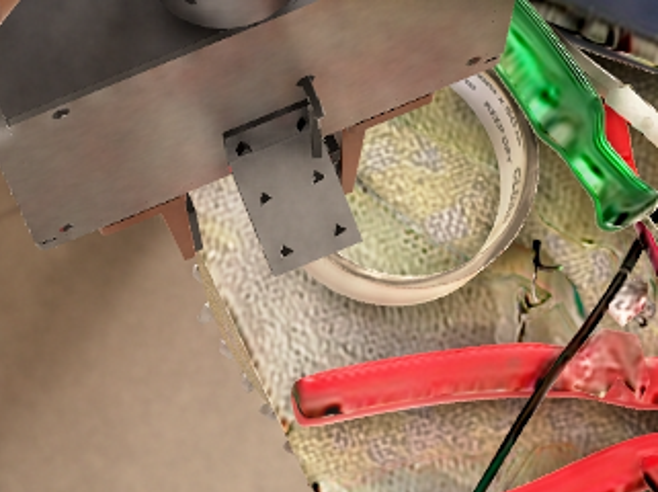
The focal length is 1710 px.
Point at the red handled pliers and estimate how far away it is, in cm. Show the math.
Position in the image: (429, 376)
Endpoints: (291, 400), (553, 364)
Size in pixels = sqrt((553 - 291)^2 + (400 - 364)^2) = 264 px
True size ≈ 8.9 cm
Depth = focal length * true size / size in pixels = 1710 * 8.9 / 264 = 57.6 cm
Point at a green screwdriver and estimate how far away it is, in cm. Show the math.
Position in the image: (531, 85)
Endpoints: (548, 145), (604, 108)
Size in pixels = sqrt((604 - 548)^2 + (145 - 108)^2) = 67 px
True size ≈ 2.2 cm
Depth = focal length * true size / size in pixels = 1710 * 2.2 / 67 = 56.1 cm
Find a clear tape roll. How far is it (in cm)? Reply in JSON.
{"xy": [490, 95], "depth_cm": 59.6}
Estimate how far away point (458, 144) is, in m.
0.61
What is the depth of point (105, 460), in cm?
140.7
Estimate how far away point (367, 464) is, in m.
0.60
